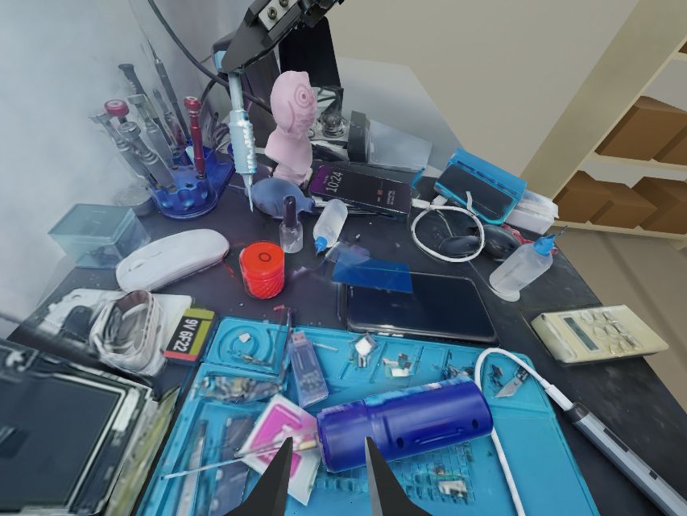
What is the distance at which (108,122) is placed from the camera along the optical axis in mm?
256

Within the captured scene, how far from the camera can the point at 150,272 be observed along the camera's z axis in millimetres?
249

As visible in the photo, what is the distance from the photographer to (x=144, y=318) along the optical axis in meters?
0.232

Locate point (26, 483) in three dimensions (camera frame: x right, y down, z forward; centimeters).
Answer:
(-16.7, 11.8, 12.8)

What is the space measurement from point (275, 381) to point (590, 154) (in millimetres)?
1768

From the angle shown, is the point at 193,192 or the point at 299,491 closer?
the point at 299,491

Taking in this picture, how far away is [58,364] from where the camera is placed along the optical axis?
152 millimetres

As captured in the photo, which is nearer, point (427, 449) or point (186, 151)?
point (427, 449)

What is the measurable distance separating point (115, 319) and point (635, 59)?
191.2cm

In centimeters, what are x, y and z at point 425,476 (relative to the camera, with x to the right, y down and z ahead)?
(5.7, 15.6, 19.0)

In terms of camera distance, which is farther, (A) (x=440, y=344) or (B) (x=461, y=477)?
(A) (x=440, y=344)

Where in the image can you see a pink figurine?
[293,93]

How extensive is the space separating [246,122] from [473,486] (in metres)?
0.308

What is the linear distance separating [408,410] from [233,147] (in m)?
0.230

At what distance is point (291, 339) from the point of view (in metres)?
0.232

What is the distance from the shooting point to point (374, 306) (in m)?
0.269

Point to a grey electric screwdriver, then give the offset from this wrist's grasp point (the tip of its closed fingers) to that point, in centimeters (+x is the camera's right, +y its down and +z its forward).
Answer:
[647,484], offset (21.9, 9.6, 10.4)

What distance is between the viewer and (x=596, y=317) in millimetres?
284

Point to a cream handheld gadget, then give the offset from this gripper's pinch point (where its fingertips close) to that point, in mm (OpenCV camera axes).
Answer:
(616, 334), offset (272, 12, 180)

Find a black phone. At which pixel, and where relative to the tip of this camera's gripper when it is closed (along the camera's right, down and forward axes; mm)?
(422, 314), offset (84, -7, 179)

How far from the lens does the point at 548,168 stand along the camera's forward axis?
1.539m
